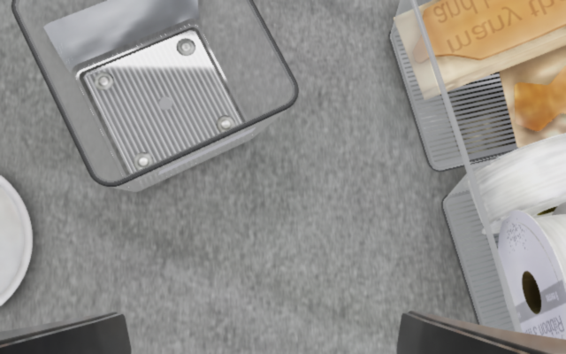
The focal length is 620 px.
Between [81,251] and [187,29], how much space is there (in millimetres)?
144

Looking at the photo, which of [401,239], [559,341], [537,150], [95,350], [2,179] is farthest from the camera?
[401,239]

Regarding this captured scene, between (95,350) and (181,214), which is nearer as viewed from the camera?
(95,350)

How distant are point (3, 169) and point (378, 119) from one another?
21.7 cm

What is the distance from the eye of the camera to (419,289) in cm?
35.7

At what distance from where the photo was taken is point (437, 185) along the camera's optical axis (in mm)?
372

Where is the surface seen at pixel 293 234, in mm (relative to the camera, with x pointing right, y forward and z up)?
(6, 353, -33)

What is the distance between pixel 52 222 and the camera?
33.6cm

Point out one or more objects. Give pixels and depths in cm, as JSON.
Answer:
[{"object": "clear tray", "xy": [184, 117], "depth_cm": 35.5}]

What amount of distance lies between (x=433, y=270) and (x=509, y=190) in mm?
74

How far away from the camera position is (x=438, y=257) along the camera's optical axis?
362 millimetres

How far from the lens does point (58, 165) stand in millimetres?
343

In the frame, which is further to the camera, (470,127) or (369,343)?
(470,127)

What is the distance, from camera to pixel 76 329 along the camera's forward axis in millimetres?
94

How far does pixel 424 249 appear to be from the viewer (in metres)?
0.362

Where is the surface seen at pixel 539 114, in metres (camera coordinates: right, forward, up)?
(0.148, 0.356, 0.036)

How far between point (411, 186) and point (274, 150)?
0.085 m

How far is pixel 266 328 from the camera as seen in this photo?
33.9cm
